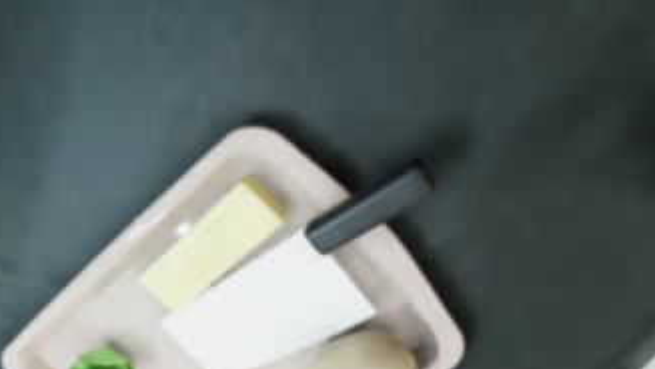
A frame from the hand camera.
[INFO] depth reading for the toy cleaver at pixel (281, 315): 26 centimeters
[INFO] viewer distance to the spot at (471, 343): 26 centimeters
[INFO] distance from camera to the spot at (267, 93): 23 centimeters
